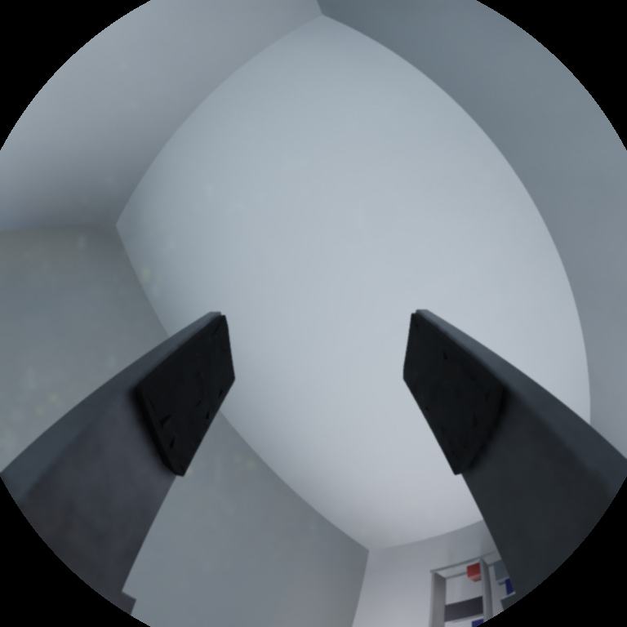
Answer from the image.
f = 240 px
depth of the spot at column 231, row 201
1.42 m.
Depth estimate for the spot at column 242, row 209, please.
1.41 m.
Quick one: depth of the spot at column 406, row 338?
1.32 m.
What's the range from the camera to the spot at column 335, row 325?
1.41 m.
how far behind the spot at column 513, row 217, depth-wise, is the spot at column 202, row 482?
0.33 m.
